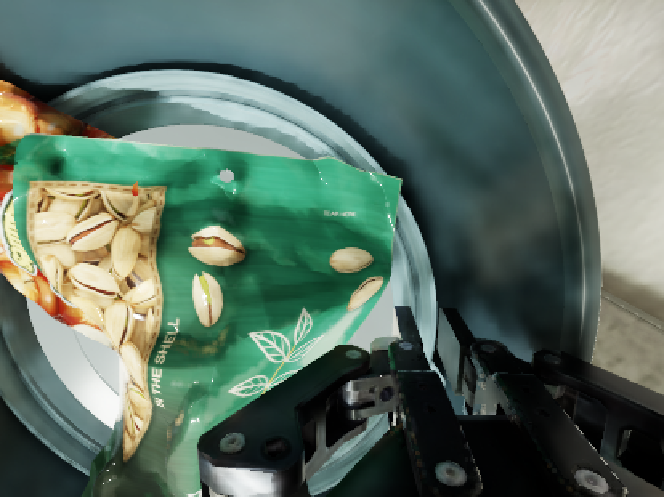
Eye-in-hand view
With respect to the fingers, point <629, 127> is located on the right.
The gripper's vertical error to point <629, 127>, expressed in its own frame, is 0.100 meters up.
